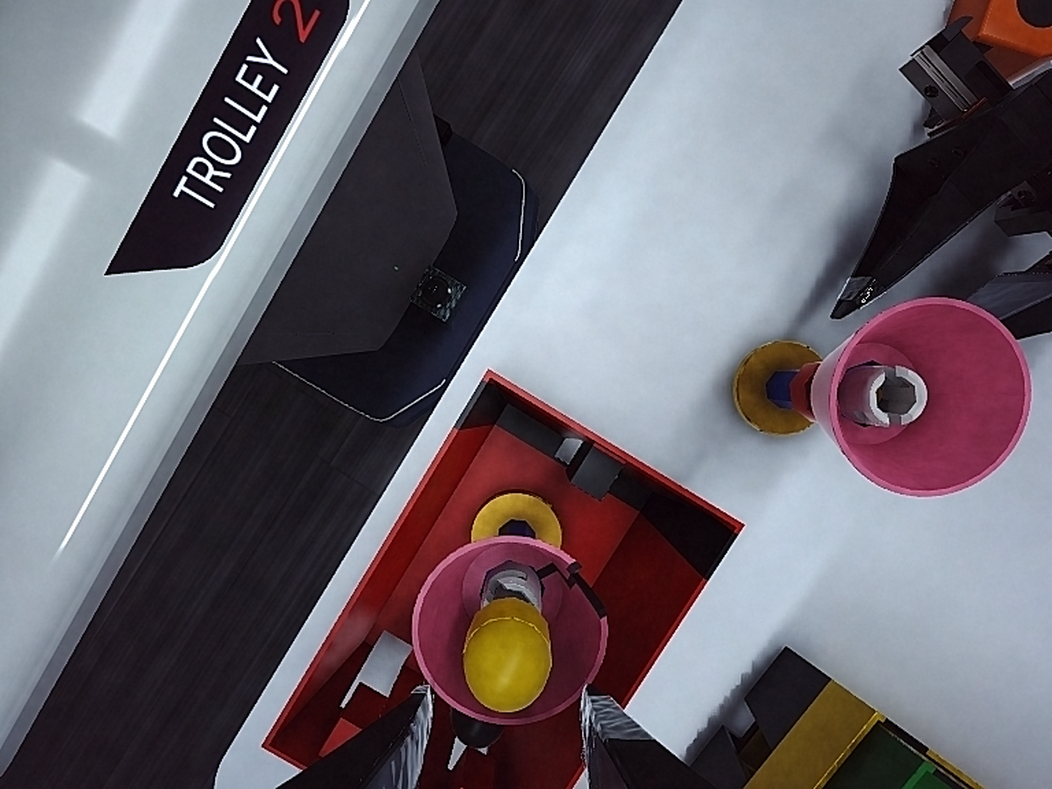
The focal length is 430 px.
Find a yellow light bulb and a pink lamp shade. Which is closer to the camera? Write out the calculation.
Yellow light bulb: pixel (503, 644), depth ≈ 12.8 cm
Pink lamp shade: pixel (978, 392), depth ≈ 15.9 cm
Depths: 12.8 < 15.9
Closer to the camera: yellow light bulb
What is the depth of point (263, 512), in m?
0.925
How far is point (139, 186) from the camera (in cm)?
14.9
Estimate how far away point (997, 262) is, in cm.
23.6
